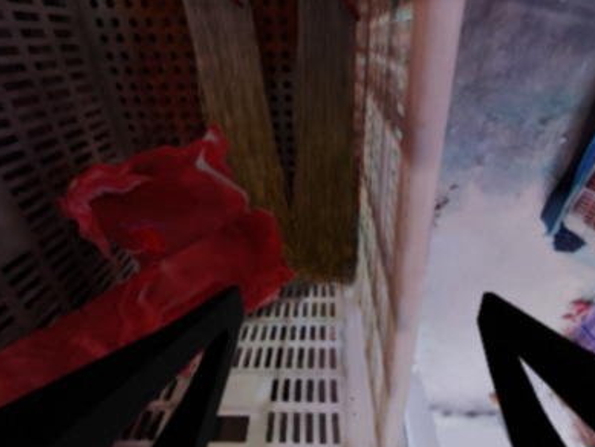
From this vantage point, how far off is point (130, 337), in cm? Write numbers in words.
Answer:
thirty-eight centimetres
What depth does the camera see point (271, 26) at, in cm? Write numbers in words.
Answer:
forty-two centimetres
What's the camera's distance to point (224, 65), in cm? Write numbers in words.
Answer:
forty centimetres
